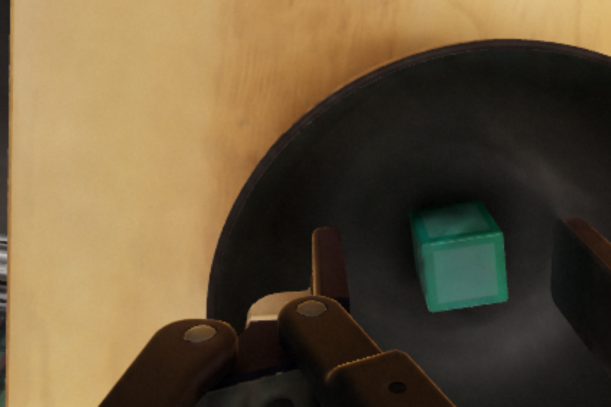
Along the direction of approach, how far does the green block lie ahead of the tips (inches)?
2.3 inches
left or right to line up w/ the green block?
Right
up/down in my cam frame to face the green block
Down
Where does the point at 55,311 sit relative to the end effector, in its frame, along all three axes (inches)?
5.3 inches left, 2.7 inches down, 3.9 inches forward
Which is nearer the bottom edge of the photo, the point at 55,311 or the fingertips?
The point at 55,311
